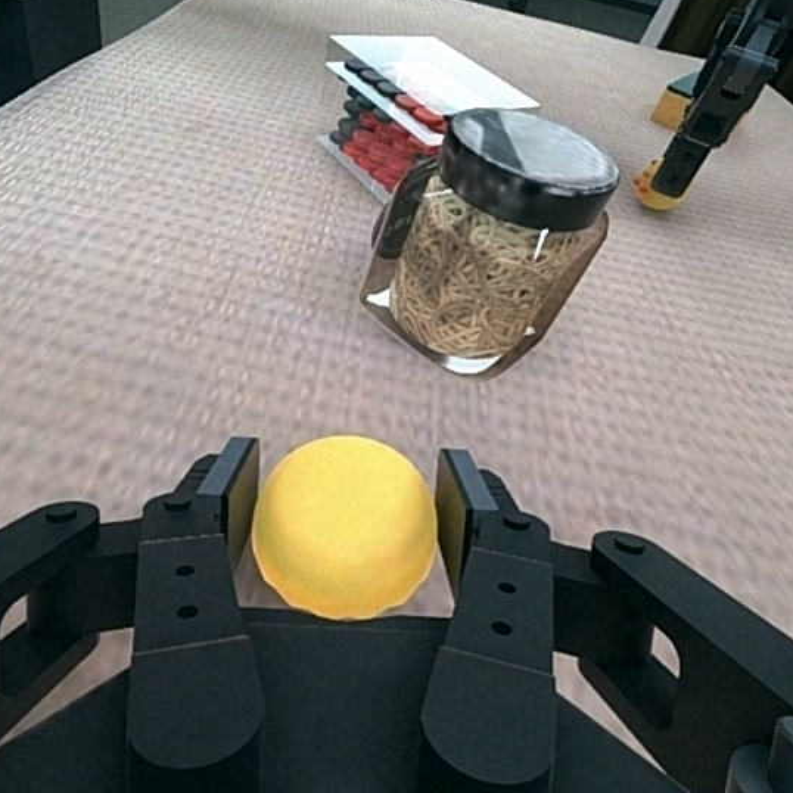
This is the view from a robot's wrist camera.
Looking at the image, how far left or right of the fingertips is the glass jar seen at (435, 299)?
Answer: Right by 34 millimeters.
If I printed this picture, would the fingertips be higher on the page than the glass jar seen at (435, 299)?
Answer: No.
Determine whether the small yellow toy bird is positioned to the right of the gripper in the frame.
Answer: Yes.
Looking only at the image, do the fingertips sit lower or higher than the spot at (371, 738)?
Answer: Higher.
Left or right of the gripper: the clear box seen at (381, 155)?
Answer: Right.
